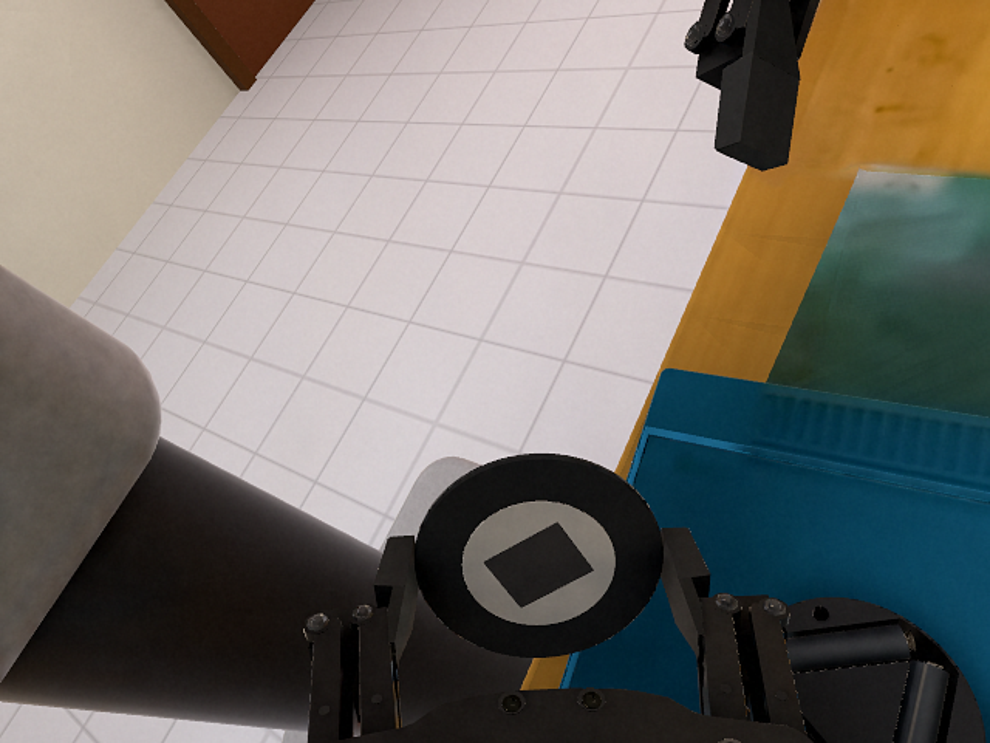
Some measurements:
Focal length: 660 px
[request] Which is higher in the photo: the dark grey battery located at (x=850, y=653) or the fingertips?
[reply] The fingertips are higher in the photo.
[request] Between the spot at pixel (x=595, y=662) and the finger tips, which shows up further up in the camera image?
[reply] The finger tips are further up in the camera image.
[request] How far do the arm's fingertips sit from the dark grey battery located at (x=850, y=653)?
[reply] That's about 4.3 in.
